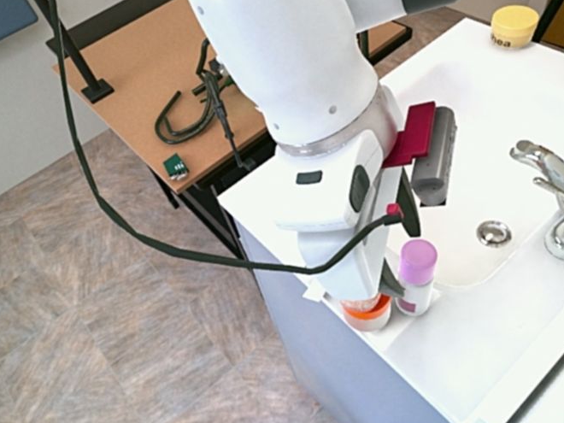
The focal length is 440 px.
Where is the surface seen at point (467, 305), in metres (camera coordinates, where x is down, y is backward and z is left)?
(0.113, -0.518, -0.223)

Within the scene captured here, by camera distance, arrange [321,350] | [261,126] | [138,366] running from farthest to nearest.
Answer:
[138,366] > [261,126] > [321,350]

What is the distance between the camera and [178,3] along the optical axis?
1247 mm

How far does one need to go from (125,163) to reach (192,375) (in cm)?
110.8

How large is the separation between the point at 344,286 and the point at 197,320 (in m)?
1.277

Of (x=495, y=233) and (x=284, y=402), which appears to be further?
(x=284, y=402)

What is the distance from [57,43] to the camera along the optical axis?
37.9 centimetres

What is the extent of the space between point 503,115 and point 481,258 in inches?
11.34

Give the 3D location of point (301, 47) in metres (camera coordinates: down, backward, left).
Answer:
(-0.094, -0.256, -0.011)

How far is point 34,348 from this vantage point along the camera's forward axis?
157.5 cm

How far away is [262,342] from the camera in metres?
1.434

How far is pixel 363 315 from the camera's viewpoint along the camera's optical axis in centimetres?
48.0

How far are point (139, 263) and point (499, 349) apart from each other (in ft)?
4.831

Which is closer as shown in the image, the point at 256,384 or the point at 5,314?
the point at 256,384

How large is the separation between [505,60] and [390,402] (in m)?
0.613

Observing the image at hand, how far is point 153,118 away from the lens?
0.955 metres

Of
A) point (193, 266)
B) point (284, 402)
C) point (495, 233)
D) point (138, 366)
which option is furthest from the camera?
point (193, 266)

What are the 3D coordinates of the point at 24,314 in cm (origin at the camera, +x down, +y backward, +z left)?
(38.5, -167.2, 96.3)

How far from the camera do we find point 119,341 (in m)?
1.531

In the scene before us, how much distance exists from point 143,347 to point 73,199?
2.816ft

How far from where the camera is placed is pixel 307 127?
296 mm

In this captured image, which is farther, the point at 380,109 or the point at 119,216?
the point at 119,216

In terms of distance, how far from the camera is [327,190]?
297 millimetres
